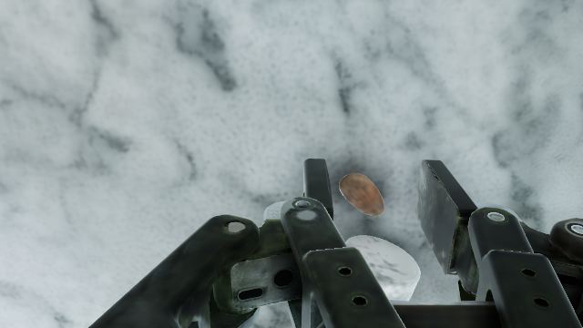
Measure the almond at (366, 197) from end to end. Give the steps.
Physical span ~ 2.0 cm
Edge pixels: (344, 175), (382, 214)
Span in the image = sqrt((382 - 344)**2 + (214 - 175)**2) = 54 px
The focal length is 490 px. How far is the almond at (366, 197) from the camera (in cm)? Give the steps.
Distance = focal length * physical span / span in the image = 490 * 2.0 / 54 = 18.1 cm
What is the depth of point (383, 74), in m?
0.16
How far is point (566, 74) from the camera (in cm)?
16.4
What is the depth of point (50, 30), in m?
0.15
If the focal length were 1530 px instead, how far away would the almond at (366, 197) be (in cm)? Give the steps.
Distance = focal length * physical span / span in the image = 1530 * 2.0 / 54 = 56.7 cm
